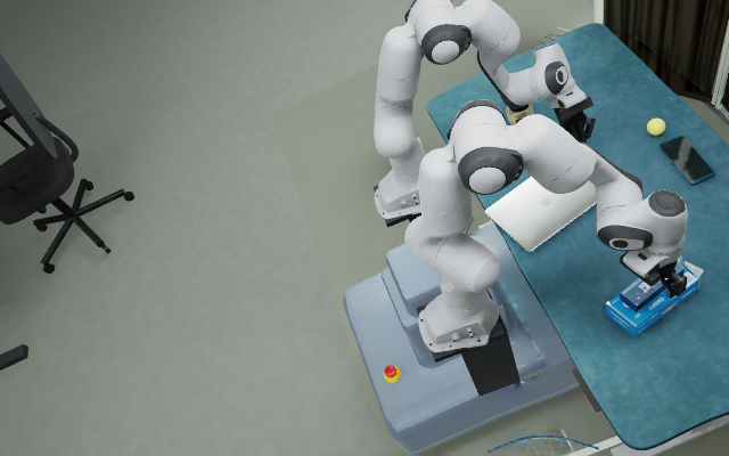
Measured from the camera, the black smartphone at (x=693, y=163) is 1.77 m away.
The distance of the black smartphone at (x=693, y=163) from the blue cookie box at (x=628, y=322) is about 0.57 m.
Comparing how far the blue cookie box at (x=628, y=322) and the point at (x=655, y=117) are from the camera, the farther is the point at (x=655, y=117).
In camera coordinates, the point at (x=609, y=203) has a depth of 1.34 m.
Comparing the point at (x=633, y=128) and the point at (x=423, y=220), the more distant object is the point at (x=633, y=128).
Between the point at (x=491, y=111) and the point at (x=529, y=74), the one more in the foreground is the point at (x=491, y=111).
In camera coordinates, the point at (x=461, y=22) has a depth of 1.46 m.
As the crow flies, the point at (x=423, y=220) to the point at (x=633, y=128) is 0.96 m.
